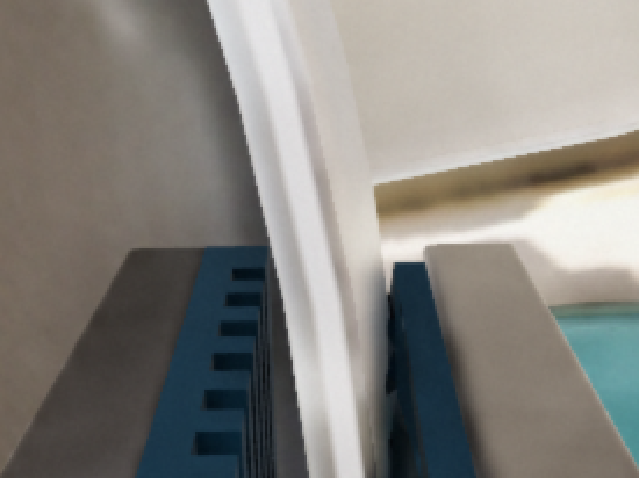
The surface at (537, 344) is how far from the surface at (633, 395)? Roughly 17.6 cm in a straight line.
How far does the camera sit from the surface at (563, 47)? It's about 18.9 cm away.
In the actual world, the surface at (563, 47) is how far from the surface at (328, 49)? It's about 13.9 cm.
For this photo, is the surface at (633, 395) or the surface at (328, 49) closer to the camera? The surface at (328, 49), I think.
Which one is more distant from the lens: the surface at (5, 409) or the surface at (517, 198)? The surface at (517, 198) is farther.
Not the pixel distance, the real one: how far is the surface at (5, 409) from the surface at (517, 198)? roughly 16.8 cm
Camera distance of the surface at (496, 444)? It's 4.7 cm away.
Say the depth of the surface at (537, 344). The camera is 5.7 cm from the surface at (537, 344).
